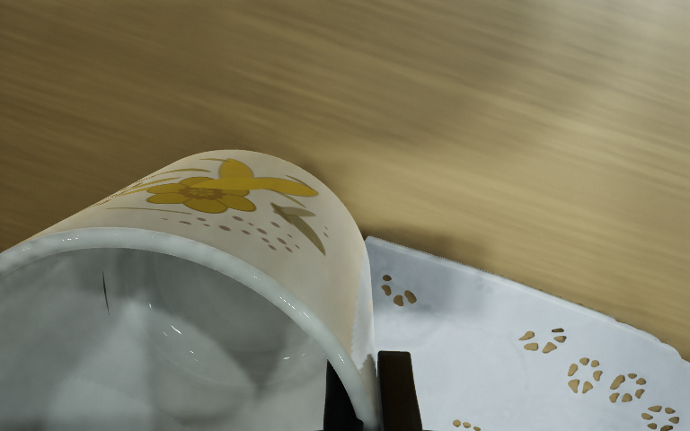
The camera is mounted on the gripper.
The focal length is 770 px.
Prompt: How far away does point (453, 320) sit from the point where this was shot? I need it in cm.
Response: It's roughly 26.5 cm from the lens.

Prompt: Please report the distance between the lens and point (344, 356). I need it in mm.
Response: About 141 mm from the camera.

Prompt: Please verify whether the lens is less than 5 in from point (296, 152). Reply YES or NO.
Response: NO.

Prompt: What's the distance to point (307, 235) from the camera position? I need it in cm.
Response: I'd estimate 17.0 cm.

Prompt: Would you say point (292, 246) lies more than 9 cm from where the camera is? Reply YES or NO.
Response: YES.

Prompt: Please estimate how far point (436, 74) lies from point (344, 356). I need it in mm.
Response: The distance is about 122 mm.

